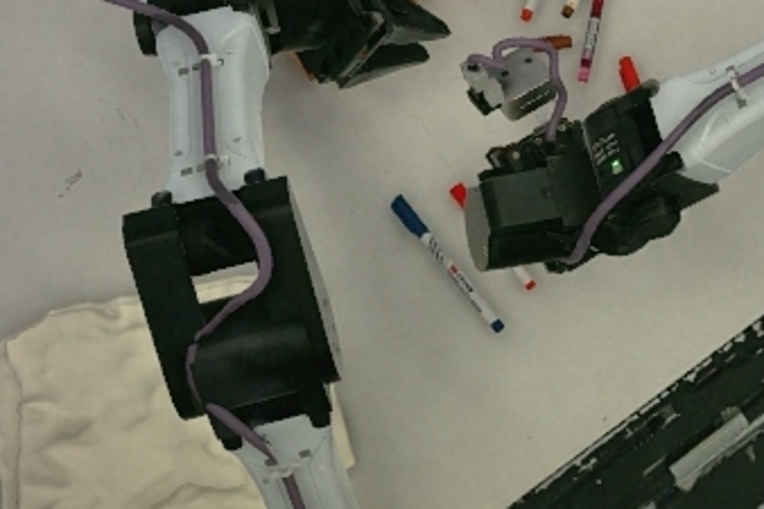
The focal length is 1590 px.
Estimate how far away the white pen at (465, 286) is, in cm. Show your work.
Real size ~ 10.1 cm
Edge pixels: (424, 235), (501, 330)
Apparent size = sqrt((501 - 424)**2 + (330 - 235)**2) = 122 px
Distance from the camera = focal length * real size / apparent size = 1590 * 10.1 / 122 = 131.6 cm
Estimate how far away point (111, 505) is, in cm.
117.9
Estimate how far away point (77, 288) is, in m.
1.276
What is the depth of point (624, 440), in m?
1.218
